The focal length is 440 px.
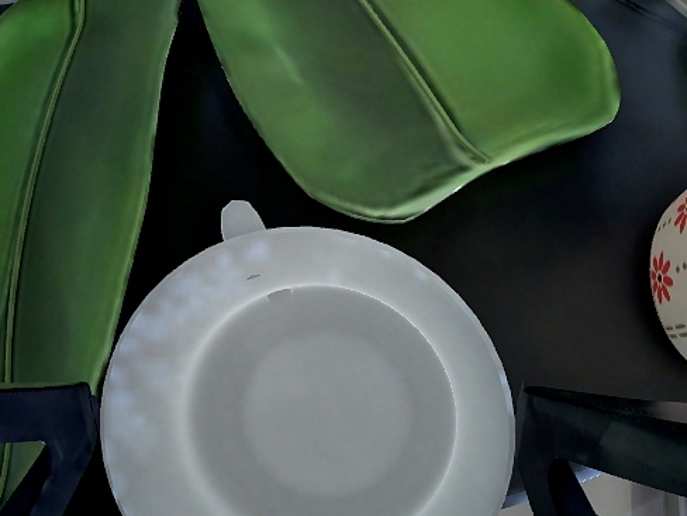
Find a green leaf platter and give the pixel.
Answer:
(320,52)

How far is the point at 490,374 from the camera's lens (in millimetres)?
65

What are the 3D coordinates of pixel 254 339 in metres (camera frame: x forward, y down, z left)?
(0.124, 0.024, 0.026)

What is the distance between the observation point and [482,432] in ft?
0.223

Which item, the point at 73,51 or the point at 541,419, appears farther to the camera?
the point at 73,51

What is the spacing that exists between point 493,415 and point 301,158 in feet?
0.309

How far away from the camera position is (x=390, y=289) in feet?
0.259

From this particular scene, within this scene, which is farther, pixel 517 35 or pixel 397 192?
pixel 517 35

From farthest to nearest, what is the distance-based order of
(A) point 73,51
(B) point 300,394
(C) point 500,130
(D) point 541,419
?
(A) point 73,51 → (C) point 500,130 → (B) point 300,394 → (D) point 541,419

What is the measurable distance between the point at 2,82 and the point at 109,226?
129mm

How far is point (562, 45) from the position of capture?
5.80 inches

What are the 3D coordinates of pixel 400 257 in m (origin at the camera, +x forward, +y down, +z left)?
(0.070, 0.000, -0.009)

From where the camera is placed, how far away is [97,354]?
0.377ft

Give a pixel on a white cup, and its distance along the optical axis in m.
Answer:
[268,385], 0.121 m

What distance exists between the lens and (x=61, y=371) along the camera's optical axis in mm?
123

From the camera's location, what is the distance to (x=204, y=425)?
113 millimetres

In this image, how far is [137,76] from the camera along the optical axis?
15.0 centimetres

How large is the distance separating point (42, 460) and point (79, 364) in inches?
2.22
